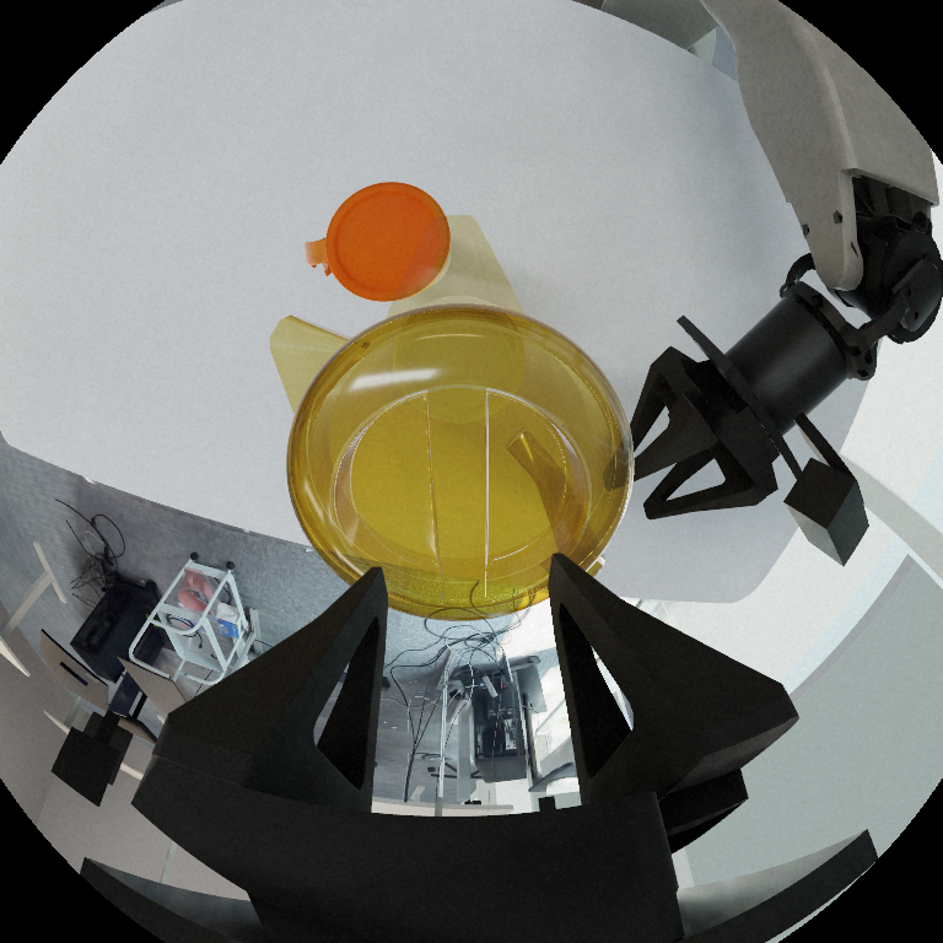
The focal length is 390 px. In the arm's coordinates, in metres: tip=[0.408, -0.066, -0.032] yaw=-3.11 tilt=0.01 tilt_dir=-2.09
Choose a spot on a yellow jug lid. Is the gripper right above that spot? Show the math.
Yellow jug lid: pixel (426, 477)
Going straight down, the gripper lands at: (464, 509)
Offset right in the image ≈ -0.016 m
Offset up in the image ≈ 0.003 m
Image right, in the arm's axes = (cos(yaw), sin(yaw)) = (cos(-3.11), sin(-3.11)) = (-1.000, -0.032)
Image up, in the arm's axes = (-sin(yaw), cos(yaw)) = (0.032, -1.000)
Move = offset right × image right + offset up × image up = -0.016 × (-1.000, -0.032) + 0.003 × (0.032, -1.000) = (0.016, -0.002) m
Target = tip + move = (0.408, -0.066) + (0.016, -0.002) = (0.424, -0.068) m
Length of the move = √(0.016² + (-0.002)²) = 0.016 m
Lined up (within 0.02 m)? 0.016 < 0.02, so yes
